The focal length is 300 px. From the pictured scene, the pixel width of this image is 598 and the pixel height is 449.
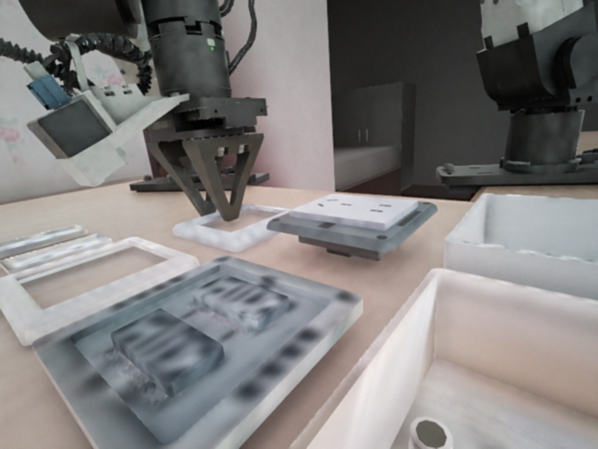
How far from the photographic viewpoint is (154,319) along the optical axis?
0.345 feet

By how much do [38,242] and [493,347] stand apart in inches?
12.55

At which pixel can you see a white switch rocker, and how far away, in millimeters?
(14, 249), 239 millimeters

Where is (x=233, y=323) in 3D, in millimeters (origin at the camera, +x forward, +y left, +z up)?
(108, 24, -35)

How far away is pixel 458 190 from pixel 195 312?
1.065ft

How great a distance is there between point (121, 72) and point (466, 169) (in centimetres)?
42.6

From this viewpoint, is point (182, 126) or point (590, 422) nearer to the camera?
point (590, 422)

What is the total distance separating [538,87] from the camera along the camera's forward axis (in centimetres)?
27.9

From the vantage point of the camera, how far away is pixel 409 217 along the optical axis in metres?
0.17

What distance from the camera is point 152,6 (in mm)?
212

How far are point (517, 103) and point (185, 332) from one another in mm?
394

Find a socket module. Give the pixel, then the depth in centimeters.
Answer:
(359, 219), 16.1 centimeters

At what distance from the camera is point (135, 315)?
118mm

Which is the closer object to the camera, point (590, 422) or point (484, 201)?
point (590, 422)

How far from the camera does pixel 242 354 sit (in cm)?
9.2

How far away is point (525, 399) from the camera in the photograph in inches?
3.24

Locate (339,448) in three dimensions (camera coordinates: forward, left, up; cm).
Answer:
(5.2, -0.7, -3.9)

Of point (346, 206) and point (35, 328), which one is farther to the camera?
point (346, 206)

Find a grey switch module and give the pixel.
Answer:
(199,365)

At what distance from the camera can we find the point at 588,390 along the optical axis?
0.07 meters
